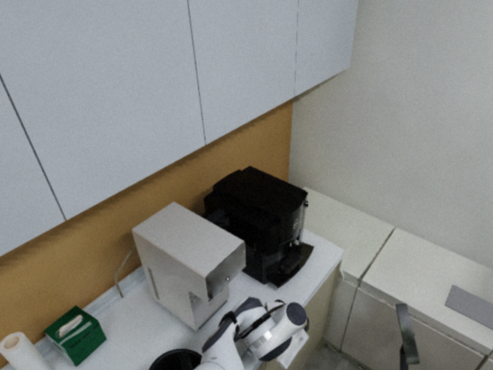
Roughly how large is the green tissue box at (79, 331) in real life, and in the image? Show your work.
True size ~ 16.5 cm
Edge pixels: (57, 350), (95, 318)
Apparent size = sqrt((95 - 57)**2 + (350 - 318)**2) = 50 px
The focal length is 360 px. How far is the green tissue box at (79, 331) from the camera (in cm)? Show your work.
Depth = focal length * true size / apparent size = 360 * 16.5 / 50 = 118.8 cm
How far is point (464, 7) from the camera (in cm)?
132.4
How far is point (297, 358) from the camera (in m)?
1.757
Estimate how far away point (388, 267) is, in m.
1.759
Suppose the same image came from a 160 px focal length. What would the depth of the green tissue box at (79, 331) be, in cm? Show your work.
Depth = focal length * true size / apparent size = 160 * 16.5 / 50 = 52.8 cm
